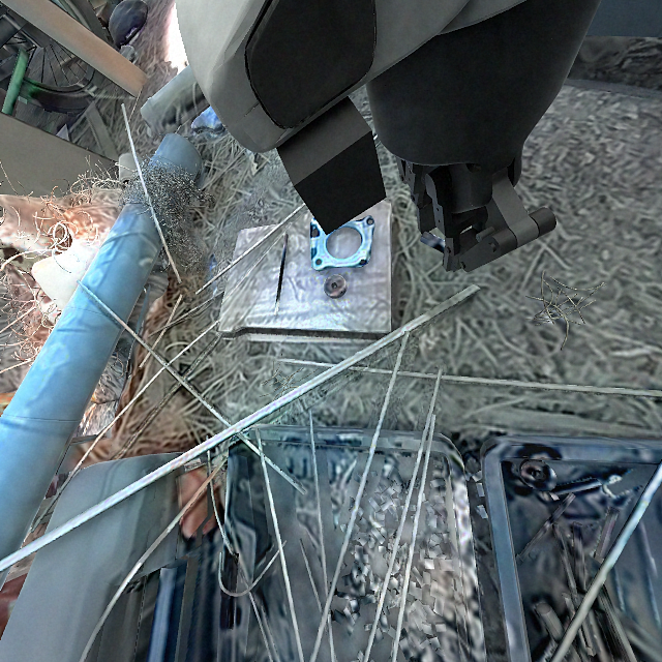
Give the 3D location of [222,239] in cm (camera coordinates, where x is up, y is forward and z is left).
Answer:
(18.0, 47.7, 21.2)

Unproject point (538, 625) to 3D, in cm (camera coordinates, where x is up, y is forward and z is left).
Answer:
(-24.6, 20.3, -17.3)

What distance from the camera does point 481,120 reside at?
3.31 inches

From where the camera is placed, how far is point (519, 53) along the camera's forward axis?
6.8 cm

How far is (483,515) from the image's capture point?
22.9 centimetres

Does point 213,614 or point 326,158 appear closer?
point 326,158

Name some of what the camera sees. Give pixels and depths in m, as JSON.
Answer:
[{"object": "long pale strip", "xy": [321, 380], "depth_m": 0.266}]

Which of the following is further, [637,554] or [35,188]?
[35,188]

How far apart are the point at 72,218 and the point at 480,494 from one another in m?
0.69

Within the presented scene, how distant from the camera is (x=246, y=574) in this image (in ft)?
0.86

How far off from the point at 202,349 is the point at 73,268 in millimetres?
220

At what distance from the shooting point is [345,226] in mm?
338

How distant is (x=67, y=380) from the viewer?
32.8cm

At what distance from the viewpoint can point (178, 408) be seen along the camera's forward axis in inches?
15.88

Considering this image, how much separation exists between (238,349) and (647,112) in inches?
23.79

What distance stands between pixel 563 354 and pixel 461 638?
0.919ft

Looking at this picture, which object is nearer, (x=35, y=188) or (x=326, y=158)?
(x=326, y=158)

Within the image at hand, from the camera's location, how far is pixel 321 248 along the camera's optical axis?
34.4 centimetres
